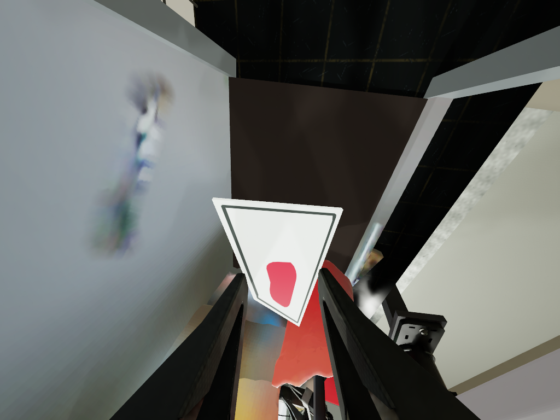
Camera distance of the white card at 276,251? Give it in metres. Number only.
0.084
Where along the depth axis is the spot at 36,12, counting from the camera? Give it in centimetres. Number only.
6.5
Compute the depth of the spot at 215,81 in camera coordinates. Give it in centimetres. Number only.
17.6
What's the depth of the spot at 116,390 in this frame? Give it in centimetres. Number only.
13.7
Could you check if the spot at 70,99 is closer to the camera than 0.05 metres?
no
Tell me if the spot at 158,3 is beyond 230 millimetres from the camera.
no
